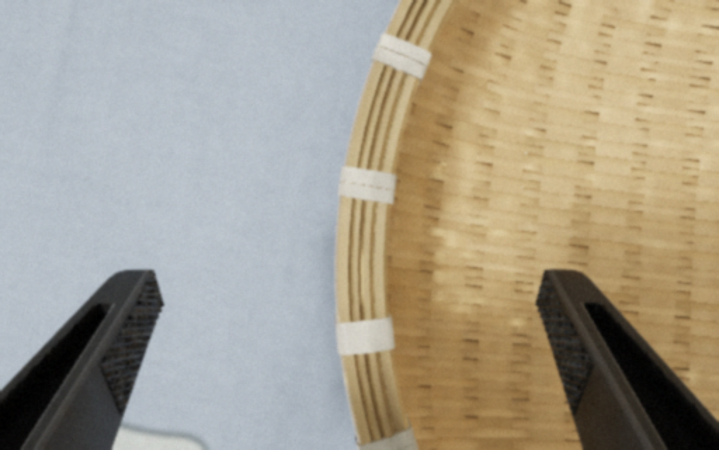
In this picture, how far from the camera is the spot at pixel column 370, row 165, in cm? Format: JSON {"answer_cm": 12.2}
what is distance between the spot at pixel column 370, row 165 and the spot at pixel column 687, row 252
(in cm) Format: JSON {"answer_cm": 14.3}
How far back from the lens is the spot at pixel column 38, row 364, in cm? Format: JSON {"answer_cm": 8.3}
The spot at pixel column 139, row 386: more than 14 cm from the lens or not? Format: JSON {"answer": true}
